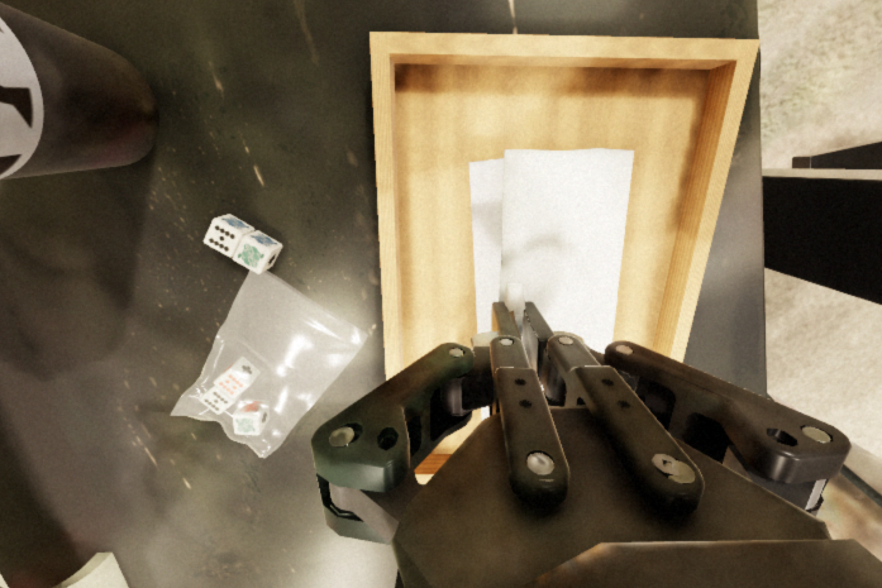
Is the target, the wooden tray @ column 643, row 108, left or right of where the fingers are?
Going by the photo, right.
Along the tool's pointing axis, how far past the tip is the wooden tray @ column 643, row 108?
About 4.0 centimeters.
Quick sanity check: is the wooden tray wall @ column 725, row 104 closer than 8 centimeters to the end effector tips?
No.
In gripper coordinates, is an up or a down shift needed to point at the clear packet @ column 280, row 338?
In the end effector's frame, pointing straight at the clear packet @ column 280, row 338 requires the gripper to move down.
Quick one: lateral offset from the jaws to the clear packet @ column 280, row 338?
Approximately 12.8 centimeters to the left.
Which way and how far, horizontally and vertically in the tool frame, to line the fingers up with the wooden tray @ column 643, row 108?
It's 6.8 centimeters to the right and 9.7 centimeters up.
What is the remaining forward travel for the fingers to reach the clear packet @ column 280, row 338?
3.1 centimeters in the pointing direction.
